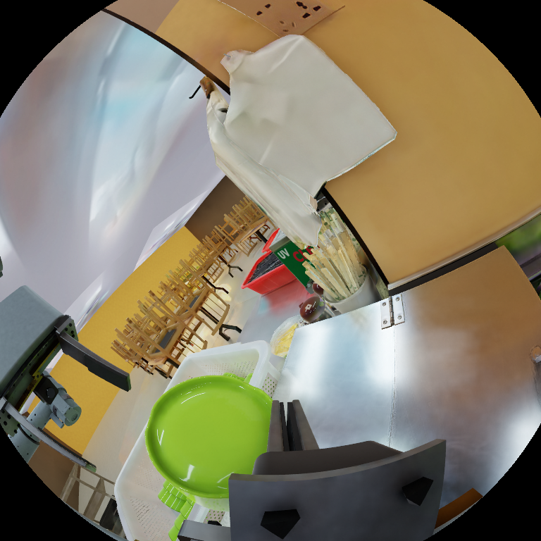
[request] The wrapped wooden chopsticks near column 337, row 276 or the hanging white plastic bags near column 308, row 109, farther from camera?
[reply] the wrapped wooden chopsticks
[request] The point at column 231, row 155 or the point at column 464, row 359, farther from camera?
[reply] the point at column 231, row 155
[request] Compute the depth of the point at column 480, row 275 in camera coordinates. Give it in mm.
[reply] 200 millimetres
[request] Between the hanging white plastic bags near column 308, row 109 and the wrapped wooden chopsticks near column 337, row 276, what's the distance, in mm?
[reply] 259 millimetres
[request] How far does the point at column 274, row 71 lie from the point of view of this shot, in mm?
[reply] 182 millimetres
[request] Can you tell how far the point at column 267, row 88 is from the camera, in mm?
[reply] 196 millimetres
[request] Guess how far the point at column 487, row 256 is from the lens. Give it in mm.
[reply] 202 millimetres
